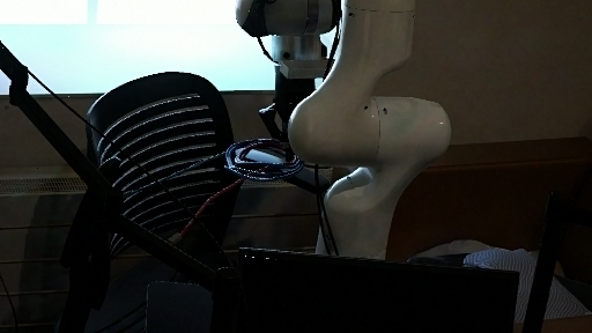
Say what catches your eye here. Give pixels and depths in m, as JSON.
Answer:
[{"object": "black office chair", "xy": [175, 86], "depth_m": 3.681}]

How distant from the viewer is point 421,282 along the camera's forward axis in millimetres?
2665

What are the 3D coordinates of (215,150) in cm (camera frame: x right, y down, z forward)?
(-15.8, -3.1, 375.9)

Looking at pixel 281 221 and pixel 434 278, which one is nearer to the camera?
pixel 434 278

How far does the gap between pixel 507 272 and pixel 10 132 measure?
4.719 ft

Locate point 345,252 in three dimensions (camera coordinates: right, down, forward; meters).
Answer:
(0.077, 0.135, 2.996)

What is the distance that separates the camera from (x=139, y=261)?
390.2cm

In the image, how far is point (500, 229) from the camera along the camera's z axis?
13.256 feet

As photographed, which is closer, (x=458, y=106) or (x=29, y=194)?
(x=29, y=194)

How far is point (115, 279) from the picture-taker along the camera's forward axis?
3902 millimetres

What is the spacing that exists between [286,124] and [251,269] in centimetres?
82.8

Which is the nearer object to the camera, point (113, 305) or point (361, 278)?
point (361, 278)

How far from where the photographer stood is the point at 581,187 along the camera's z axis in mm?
4073

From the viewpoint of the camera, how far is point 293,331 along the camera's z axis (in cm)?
265.7

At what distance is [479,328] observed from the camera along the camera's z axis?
2683 millimetres

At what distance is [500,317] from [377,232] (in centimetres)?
36.1

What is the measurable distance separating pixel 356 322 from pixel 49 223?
4.158ft

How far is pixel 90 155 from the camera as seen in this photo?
3.399 m
